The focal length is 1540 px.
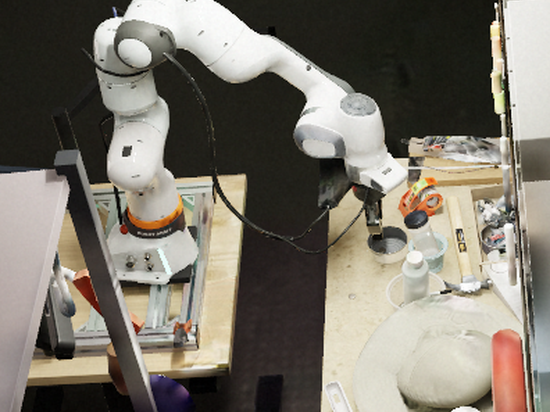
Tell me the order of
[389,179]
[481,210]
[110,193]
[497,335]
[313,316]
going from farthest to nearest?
[313,316]
[110,193]
[481,210]
[389,179]
[497,335]

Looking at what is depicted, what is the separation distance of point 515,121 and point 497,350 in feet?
1.270

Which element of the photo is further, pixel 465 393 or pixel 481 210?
pixel 481 210

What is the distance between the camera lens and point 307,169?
499.1 cm

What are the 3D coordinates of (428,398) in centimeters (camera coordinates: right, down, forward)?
(28.3, 35.6, 283.5)

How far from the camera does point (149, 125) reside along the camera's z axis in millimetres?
3207

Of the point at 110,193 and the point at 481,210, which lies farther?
the point at 110,193

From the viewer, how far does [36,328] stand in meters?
1.934

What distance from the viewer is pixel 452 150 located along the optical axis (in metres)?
3.406

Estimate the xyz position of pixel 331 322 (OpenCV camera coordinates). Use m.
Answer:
(0.115, 0.238, 3.136)

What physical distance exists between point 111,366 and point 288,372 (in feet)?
6.232

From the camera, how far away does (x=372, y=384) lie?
2.952m

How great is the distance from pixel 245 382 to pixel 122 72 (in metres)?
1.483

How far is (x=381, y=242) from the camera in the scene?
3.290 m

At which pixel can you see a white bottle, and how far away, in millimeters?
(420, 285), 3006 millimeters

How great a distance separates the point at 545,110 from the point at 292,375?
2.376 meters

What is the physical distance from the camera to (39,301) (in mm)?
1955

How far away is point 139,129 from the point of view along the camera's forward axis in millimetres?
3189
